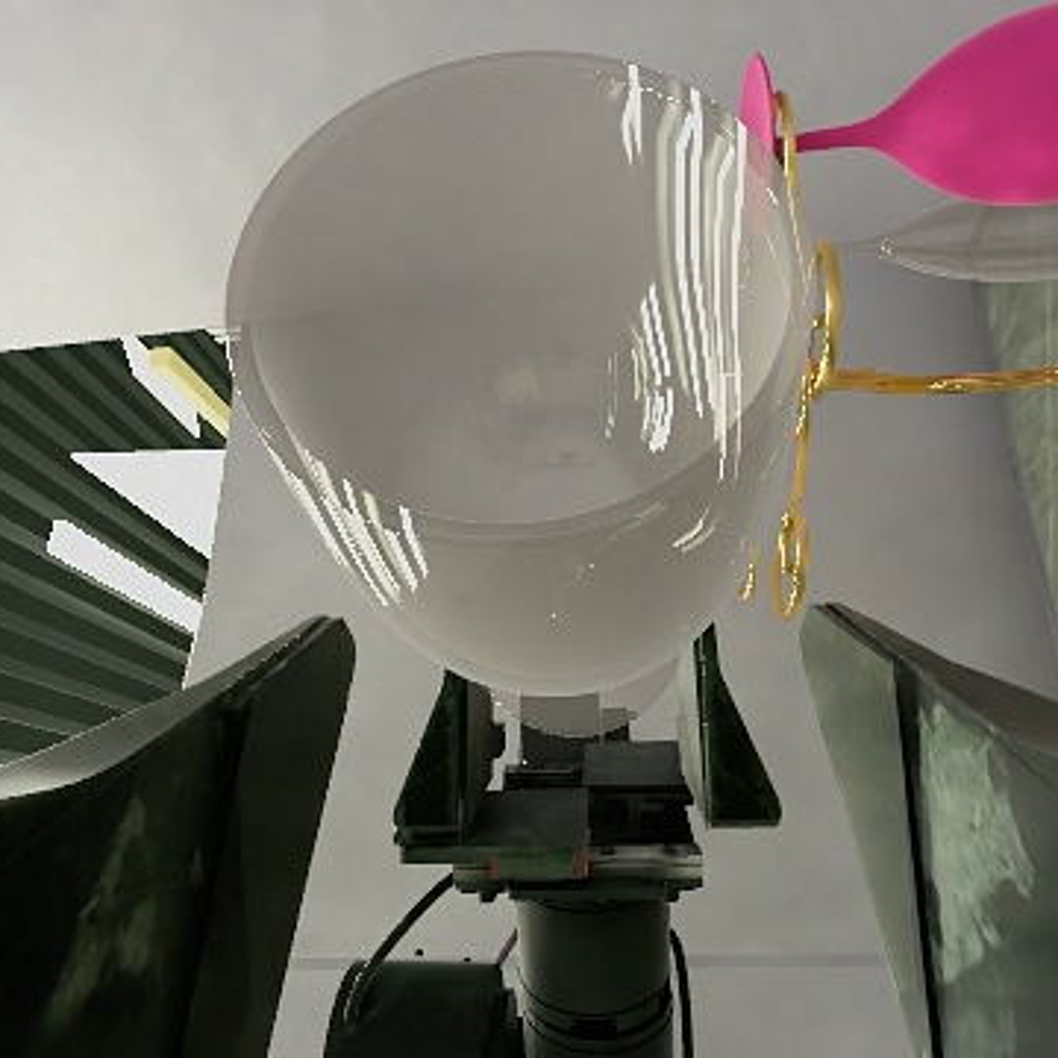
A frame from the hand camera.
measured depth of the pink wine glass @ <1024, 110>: 30.2 cm
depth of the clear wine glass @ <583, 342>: 14.7 cm
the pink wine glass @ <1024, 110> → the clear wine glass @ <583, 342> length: 27.5 cm
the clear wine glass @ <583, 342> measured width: 6.7 cm
